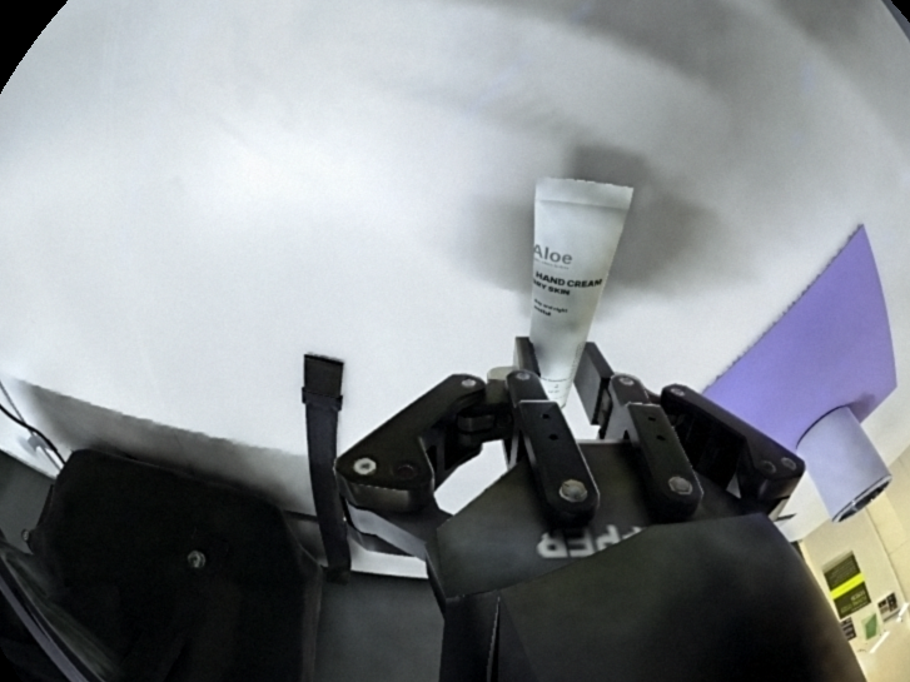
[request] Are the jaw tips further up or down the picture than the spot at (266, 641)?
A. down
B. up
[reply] B
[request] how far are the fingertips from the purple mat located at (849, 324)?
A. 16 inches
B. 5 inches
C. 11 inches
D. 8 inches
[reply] C
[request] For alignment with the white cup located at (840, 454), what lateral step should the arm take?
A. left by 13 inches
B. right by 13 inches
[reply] B
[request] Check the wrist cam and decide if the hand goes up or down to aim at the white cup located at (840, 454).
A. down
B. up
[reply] A
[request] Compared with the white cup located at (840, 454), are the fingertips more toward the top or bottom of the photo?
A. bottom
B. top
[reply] B
